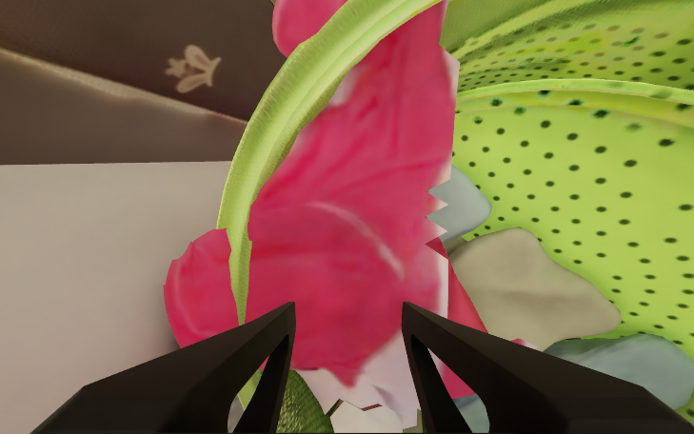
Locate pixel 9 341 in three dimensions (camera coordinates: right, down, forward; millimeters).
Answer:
(-161, 59, 112)

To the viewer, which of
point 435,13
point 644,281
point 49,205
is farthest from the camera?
point 644,281

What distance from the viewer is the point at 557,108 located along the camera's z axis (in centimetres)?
15.0

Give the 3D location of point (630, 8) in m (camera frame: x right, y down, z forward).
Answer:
(0.138, -0.102, 0.123)

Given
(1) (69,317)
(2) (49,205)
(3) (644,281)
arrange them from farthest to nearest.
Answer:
(3) (644,281) > (2) (49,205) > (1) (69,317)

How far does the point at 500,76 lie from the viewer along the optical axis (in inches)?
7.97

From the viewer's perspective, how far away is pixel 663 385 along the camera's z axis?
0.674 ft

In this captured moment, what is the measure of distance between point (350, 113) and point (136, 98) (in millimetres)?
357

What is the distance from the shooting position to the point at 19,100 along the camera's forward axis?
234mm

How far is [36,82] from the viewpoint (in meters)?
0.23

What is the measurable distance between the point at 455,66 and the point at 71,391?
26.1 cm

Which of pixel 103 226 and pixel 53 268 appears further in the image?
pixel 103 226

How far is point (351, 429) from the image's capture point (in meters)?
0.19

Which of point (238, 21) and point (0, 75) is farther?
point (238, 21)

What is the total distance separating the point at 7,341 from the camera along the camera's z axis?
0.366 ft

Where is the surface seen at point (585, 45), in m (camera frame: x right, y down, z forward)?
(0.145, -0.105, 0.153)

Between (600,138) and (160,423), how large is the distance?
0.729ft

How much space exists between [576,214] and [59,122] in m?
0.52

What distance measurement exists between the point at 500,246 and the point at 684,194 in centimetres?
9.9

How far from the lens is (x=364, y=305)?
0.537 feet

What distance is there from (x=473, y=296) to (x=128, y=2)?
17.51 inches

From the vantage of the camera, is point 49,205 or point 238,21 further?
point 238,21

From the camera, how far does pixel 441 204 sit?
6.19 inches
